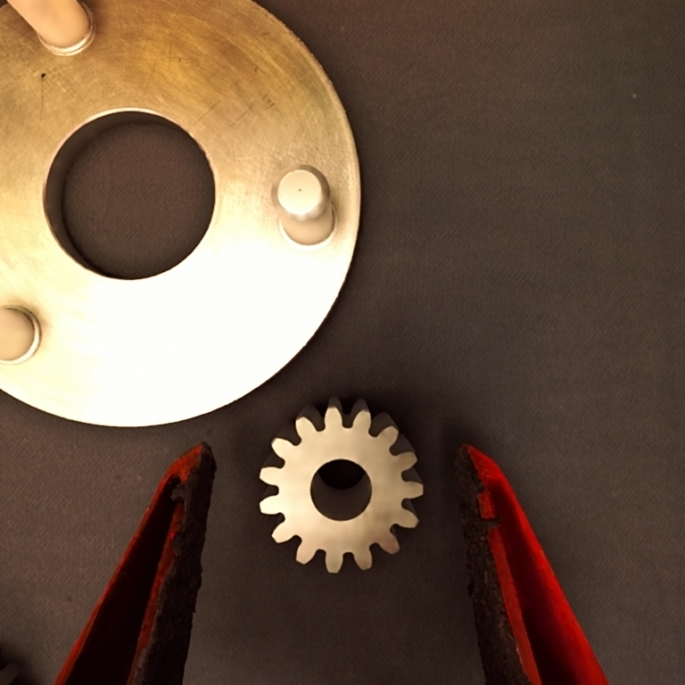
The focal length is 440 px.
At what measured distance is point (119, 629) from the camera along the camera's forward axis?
0.08 metres

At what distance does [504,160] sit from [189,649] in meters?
0.18

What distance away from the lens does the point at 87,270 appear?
0.13m

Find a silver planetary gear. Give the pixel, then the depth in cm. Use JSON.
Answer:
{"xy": [385, 483], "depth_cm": 11.3}

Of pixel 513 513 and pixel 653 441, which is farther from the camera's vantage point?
pixel 653 441

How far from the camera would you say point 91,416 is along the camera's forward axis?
0.428ft

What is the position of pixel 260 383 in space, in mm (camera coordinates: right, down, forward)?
(-24, 12, 131)

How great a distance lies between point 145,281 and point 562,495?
0.467ft

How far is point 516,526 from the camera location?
0.10 meters

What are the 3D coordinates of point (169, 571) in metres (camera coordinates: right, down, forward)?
(-0.032, 0.042, 0.082)

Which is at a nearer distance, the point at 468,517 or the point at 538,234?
the point at 468,517

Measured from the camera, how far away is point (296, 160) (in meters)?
0.13

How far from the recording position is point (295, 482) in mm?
113

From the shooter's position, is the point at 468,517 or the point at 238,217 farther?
the point at 238,217

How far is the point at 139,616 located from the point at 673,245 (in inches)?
6.91

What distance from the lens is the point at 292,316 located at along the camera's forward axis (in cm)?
13.1

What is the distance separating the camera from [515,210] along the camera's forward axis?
0.14 m

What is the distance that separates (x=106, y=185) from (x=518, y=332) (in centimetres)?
13.7
